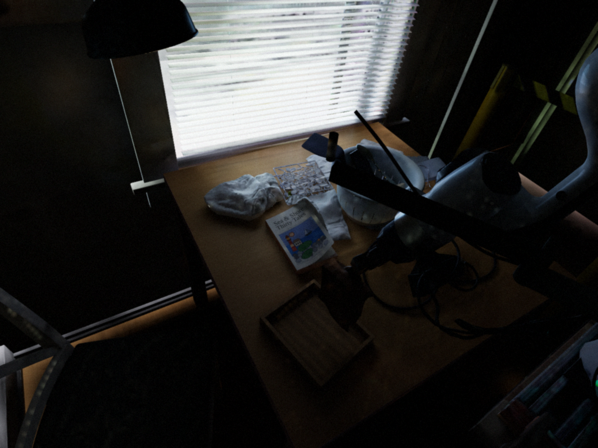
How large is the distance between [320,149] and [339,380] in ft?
2.031

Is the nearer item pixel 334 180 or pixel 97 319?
pixel 334 180

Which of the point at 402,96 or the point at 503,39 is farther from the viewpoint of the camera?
the point at 503,39

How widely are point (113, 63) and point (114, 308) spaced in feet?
3.395

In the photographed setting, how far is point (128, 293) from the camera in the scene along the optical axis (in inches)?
59.76

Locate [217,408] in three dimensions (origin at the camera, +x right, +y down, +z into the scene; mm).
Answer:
(-312, 705, 1387)

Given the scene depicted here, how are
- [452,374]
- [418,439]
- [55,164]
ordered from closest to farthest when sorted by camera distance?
1. [55,164]
2. [418,439]
3. [452,374]

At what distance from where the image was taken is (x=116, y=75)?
0.932m

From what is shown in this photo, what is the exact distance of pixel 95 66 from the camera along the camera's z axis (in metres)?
0.911

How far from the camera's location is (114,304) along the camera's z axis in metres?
1.517

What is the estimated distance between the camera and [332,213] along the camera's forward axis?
109.9 cm

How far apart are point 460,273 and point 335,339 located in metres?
0.321

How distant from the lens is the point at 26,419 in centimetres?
83.6

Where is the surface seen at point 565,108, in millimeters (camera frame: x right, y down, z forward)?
(969, -423, 1320)

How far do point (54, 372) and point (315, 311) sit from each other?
68.6 centimetres

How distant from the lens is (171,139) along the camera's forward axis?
1129 millimetres

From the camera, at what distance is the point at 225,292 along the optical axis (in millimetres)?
886
